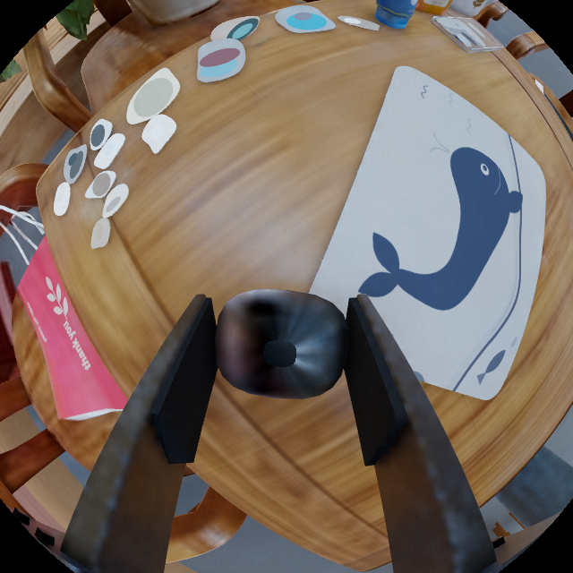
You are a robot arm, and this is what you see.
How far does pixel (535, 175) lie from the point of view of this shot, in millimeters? 147 millimeters
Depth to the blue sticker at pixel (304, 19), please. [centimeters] 14 centimeters
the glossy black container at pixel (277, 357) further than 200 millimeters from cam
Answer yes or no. no
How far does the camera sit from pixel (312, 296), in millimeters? 85 millimeters
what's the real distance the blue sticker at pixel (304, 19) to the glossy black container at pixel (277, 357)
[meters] 0.30 meters
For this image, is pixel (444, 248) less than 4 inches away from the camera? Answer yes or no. no
